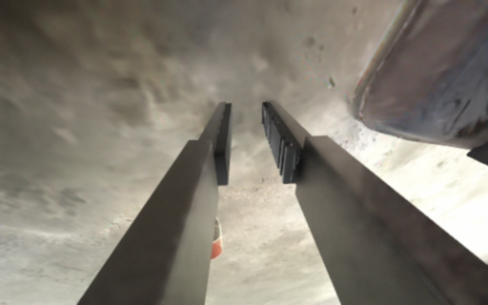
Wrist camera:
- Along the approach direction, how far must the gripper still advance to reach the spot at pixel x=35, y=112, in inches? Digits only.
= 2.6
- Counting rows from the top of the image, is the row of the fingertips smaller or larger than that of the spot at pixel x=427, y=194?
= Smaller.
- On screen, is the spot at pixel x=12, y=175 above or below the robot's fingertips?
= Below.
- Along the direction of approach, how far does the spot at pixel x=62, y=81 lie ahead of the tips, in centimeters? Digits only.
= 6.9
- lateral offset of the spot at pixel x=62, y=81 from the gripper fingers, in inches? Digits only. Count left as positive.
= 6.3
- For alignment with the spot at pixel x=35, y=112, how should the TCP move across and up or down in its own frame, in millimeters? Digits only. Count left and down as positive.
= (195, 18)
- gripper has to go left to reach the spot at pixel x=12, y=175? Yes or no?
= Yes.
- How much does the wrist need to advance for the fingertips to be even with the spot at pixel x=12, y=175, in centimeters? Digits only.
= 6.1
